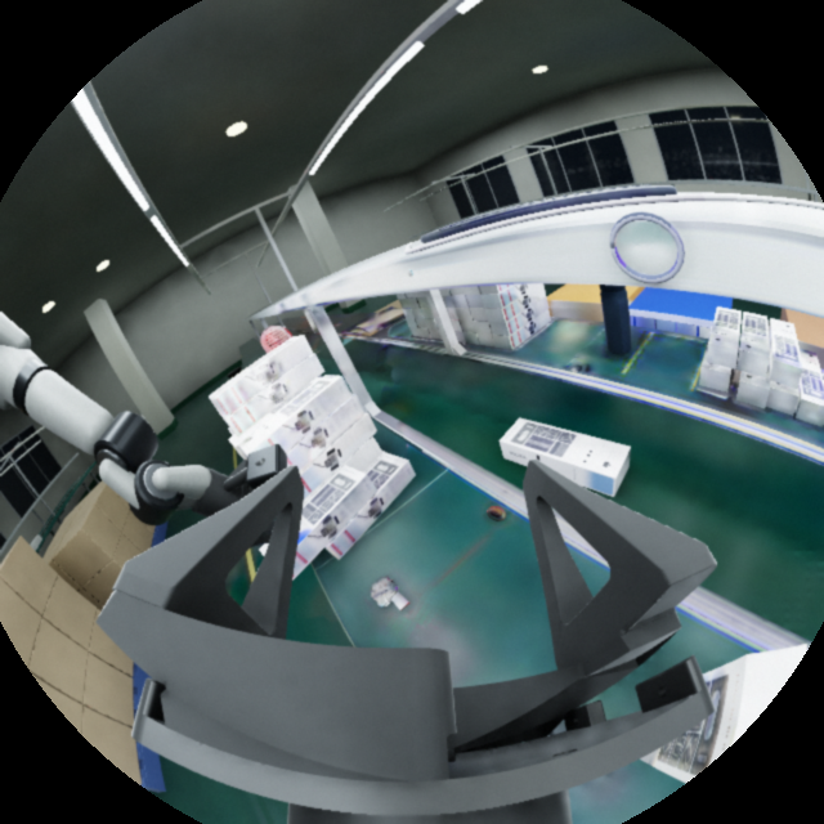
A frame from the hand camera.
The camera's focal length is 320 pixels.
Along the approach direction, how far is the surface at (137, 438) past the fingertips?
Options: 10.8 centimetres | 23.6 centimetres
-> 10.8 centimetres
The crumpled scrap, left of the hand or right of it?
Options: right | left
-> left
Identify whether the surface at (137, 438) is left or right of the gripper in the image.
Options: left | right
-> left
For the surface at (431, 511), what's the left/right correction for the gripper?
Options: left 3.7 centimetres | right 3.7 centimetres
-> right 3.7 centimetres
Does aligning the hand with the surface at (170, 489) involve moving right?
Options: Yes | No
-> No
